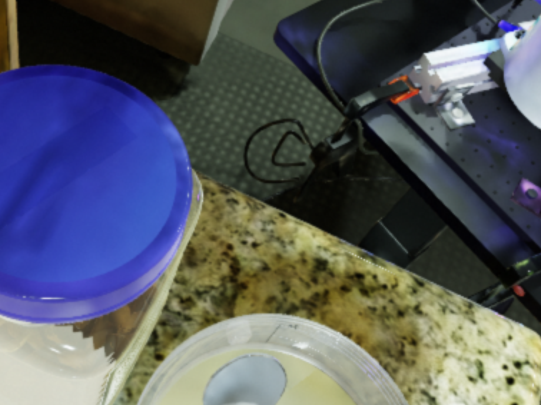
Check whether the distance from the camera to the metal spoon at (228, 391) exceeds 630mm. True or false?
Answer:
false
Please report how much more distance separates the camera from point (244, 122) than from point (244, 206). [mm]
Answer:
Estimated 1254mm.
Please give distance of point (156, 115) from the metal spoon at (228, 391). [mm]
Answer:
About 122mm apart.
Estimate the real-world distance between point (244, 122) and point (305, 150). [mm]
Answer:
I'd say 163mm.
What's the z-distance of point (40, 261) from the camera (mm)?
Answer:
Looks like 274mm.
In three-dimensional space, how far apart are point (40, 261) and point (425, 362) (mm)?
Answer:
I'd say 300mm.
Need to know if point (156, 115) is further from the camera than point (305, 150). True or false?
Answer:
false
